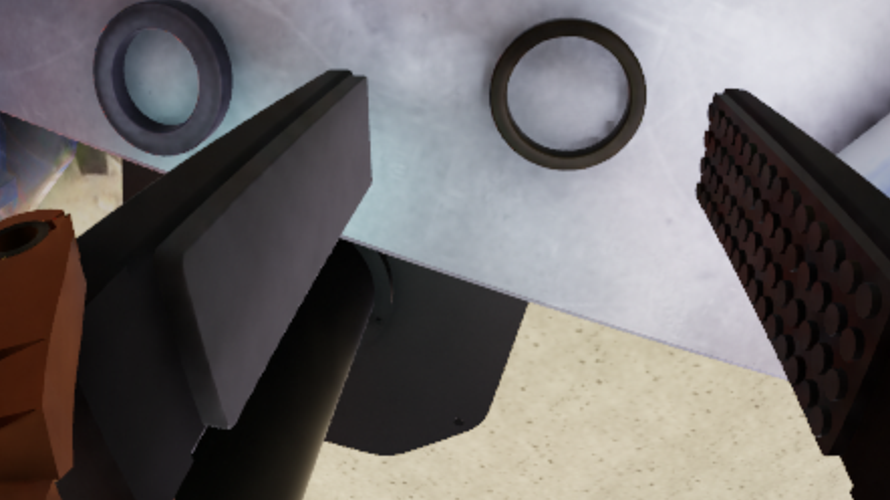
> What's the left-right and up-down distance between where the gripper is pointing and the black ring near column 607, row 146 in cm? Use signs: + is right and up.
+1.7, -1.4
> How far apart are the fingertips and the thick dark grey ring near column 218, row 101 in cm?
8.1
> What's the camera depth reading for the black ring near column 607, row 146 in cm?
14.3
